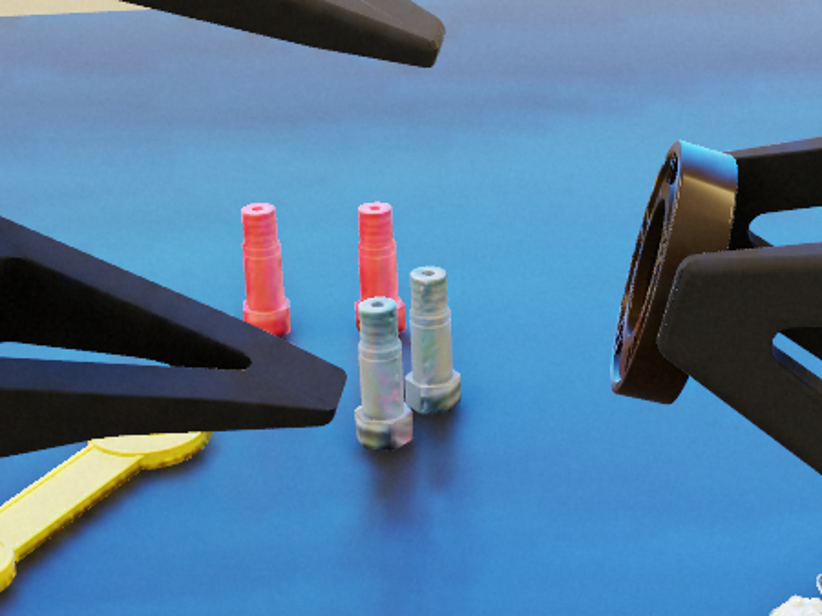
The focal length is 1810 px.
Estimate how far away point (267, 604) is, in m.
0.558
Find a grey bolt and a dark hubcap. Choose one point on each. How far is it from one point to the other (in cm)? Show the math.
Grey bolt: pixel (386, 397), depth ≈ 64.2 cm
Dark hubcap: pixel (674, 231), depth ≈ 25.2 cm
Gap across the image ≈ 8.8 cm
Depth gap = 64.2 - 25.2 = 39.0 cm
Straight-line distance = √(gap across the image² + depth gap²) = √(8.8² + 39.0²) = 40.0 cm
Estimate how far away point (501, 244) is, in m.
0.828
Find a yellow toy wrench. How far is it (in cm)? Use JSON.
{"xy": [126, 456], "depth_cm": 63.5}
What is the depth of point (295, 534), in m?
0.596
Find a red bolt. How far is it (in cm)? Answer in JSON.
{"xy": [267, 306], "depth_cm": 73.3}
